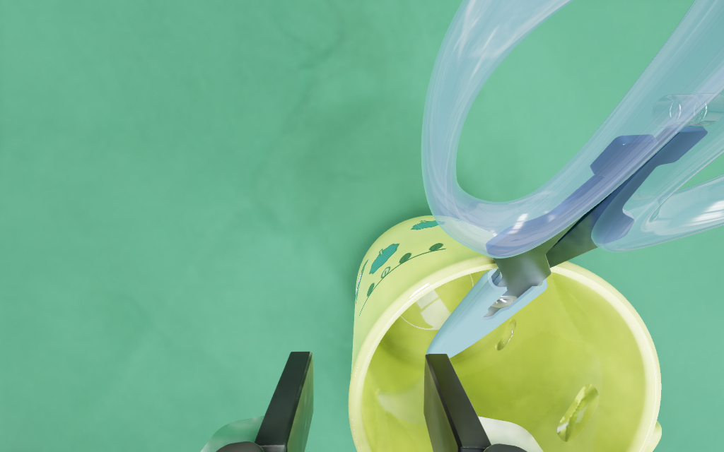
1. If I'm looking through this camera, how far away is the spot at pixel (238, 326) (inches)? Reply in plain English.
About 7 in from the camera.
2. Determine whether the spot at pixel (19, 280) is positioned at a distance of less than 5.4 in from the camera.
No
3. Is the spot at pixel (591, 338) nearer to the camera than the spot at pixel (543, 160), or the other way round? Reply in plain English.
Going with the spot at pixel (591, 338).
